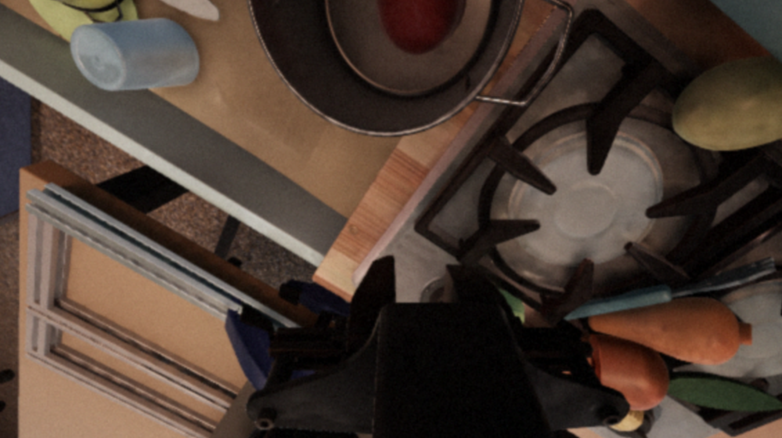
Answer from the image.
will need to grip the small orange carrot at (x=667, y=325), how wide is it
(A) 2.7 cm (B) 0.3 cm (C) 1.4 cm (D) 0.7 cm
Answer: A
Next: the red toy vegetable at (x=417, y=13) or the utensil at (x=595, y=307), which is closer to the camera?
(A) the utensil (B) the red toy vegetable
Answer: B
